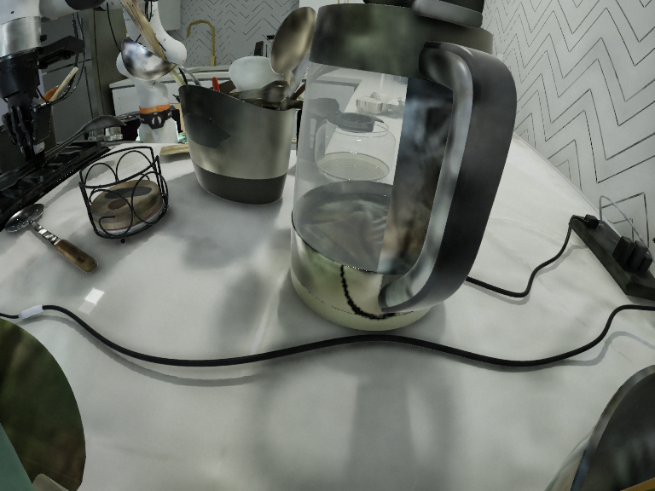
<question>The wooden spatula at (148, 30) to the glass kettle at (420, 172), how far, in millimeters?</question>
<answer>360 mm</answer>
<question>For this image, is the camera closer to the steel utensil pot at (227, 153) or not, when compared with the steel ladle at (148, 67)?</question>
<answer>no</answer>
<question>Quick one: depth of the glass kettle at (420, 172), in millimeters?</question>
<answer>177 mm</answer>
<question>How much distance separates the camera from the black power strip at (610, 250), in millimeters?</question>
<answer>355 mm</answer>
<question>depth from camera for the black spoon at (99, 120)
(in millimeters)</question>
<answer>436 mm</answer>
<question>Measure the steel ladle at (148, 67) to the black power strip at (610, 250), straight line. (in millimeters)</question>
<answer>675 mm</answer>
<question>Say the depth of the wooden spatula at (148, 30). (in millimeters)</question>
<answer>272 mm</answer>
